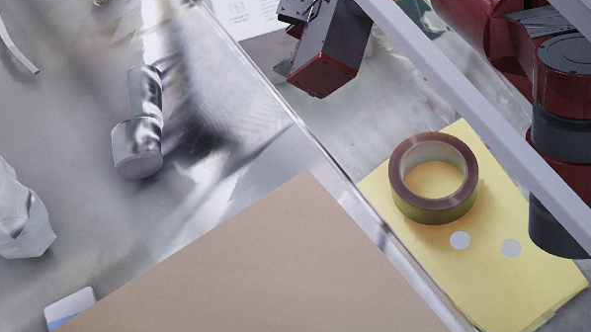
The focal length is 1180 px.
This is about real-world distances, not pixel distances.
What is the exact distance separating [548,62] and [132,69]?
417 mm

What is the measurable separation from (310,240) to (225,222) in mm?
59

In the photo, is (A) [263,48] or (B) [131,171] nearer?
(B) [131,171]

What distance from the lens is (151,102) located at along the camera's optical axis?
3.336ft

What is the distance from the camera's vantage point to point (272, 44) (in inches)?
59.40

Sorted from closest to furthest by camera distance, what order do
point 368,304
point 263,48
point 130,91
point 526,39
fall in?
point 368,304
point 526,39
point 130,91
point 263,48

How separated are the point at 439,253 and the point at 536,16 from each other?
2.190ft

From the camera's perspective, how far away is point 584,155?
761 mm

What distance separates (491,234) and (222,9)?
44.3 cm

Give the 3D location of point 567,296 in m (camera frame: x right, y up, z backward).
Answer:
(0.323, -0.155, -1.397)

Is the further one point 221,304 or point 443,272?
point 443,272

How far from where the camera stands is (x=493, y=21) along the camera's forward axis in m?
0.816

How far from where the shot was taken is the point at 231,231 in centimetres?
78.0

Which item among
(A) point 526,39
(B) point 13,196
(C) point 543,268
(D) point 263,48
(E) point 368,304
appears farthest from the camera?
(D) point 263,48

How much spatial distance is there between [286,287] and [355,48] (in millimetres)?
433

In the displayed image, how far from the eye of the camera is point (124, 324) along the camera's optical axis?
0.756 meters

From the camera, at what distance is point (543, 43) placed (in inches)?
30.48

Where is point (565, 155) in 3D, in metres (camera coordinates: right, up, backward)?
(0.176, 0.007, -0.765)

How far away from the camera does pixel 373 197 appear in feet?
4.889

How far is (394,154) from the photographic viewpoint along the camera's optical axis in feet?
4.759

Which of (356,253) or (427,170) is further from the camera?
(427,170)

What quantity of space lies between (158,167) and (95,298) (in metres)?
0.126

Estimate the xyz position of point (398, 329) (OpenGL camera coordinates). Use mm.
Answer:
(64, -102, -732)
